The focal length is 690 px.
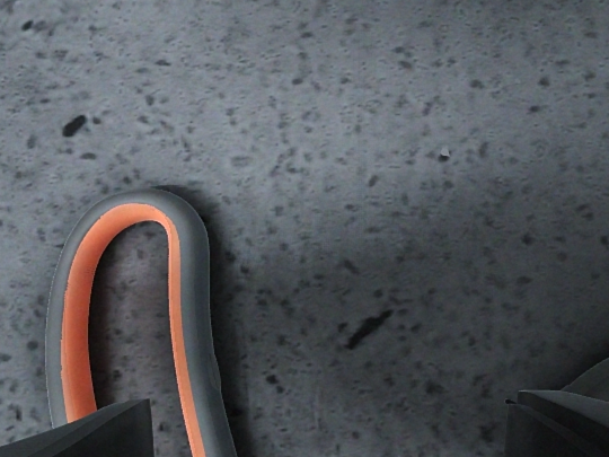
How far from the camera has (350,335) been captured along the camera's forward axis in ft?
0.477

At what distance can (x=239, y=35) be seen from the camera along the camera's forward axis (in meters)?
0.161

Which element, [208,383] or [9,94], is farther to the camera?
[9,94]

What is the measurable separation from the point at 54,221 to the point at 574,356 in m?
0.116

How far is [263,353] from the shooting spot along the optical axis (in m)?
0.146

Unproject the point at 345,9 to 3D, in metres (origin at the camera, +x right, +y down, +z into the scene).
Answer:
(0.010, -0.051, 0.160)

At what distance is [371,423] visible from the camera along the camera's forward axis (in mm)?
141

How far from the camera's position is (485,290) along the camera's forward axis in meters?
0.145

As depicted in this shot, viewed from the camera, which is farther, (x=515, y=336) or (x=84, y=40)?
(x=84, y=40)

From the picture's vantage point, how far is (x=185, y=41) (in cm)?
16.2

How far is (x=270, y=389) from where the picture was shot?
0.144 metres

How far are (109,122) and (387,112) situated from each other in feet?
0.208

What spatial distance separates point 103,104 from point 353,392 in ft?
0.283

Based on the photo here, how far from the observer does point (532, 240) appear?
0.146m

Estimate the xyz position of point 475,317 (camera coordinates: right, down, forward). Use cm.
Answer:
(3.6, 1.9, 14.4)

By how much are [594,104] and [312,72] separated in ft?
0.205

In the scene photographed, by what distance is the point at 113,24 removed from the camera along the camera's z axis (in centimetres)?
16.4

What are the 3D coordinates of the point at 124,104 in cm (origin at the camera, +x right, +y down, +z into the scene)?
(-4.1, -2.9, 16.0)

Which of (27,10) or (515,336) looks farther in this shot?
(27,10)

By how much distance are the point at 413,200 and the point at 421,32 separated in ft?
0.129

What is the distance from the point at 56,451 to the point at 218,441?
0.080m
